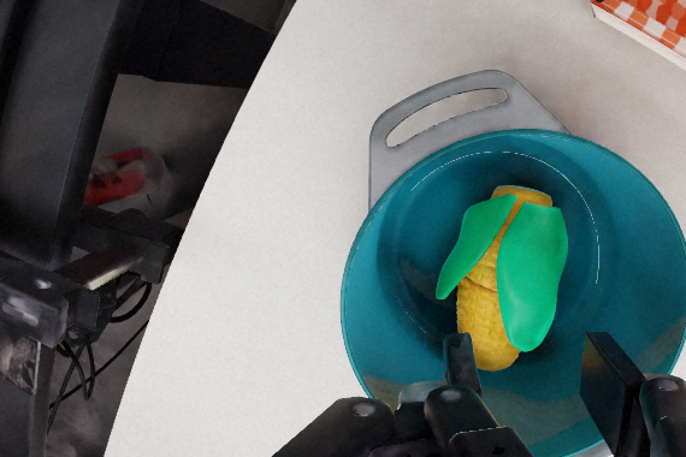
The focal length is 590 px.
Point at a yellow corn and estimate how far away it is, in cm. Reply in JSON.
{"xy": [507, 313], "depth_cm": 21.9}
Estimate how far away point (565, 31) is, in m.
0.234
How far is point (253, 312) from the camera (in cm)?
26.4
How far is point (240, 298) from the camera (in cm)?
26.3
